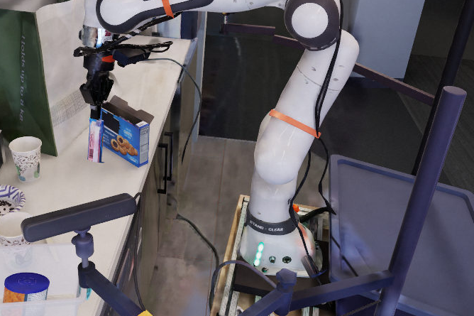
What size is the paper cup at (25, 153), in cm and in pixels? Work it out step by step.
Real span ≈ 13.5 cm
Edges: (25, 136), (25, 183)
Span in the image = 183 - 136 = 47 px
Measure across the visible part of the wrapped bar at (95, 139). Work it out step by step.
Real span ≈ 11.0 cm
Edges: (95, 119), (95, 161)
Span in the image = 161 - 119 = 42 px
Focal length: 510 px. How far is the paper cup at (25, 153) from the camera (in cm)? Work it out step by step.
Distance from the camera = focal length · real span / span in the image = 510 · 13.5 / 47 = 146.5 cm
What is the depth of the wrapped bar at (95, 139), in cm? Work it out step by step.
Distance from the camera = focal length · real span / span in the image = 510 · 11.0 / 42 = 133.6 cm
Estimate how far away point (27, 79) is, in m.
1.544
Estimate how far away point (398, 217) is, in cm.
130.3
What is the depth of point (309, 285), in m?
1.250
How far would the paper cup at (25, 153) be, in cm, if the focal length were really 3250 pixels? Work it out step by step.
Distance from the camera = focal length · real span / span in the image = 3250 · 13.5 / 47 = 933.5 cm
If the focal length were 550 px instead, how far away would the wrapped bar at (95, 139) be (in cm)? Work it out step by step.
Distance from the camera = focal length · real span / span in the image = 550 · 11.0 / 42 = 144.0 cm
